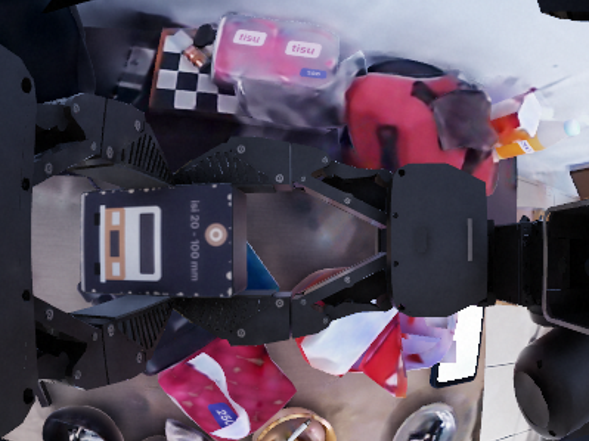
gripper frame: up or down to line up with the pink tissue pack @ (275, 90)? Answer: Up.
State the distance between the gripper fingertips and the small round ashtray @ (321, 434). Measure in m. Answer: 0.317 m.
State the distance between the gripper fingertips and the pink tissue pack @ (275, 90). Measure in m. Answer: 0.428 m.
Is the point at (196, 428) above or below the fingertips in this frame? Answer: Below.
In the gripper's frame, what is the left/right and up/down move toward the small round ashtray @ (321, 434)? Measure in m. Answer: 0.099 m to the right, then 0.226 m down.
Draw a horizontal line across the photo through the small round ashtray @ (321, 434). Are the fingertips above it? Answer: Yes.
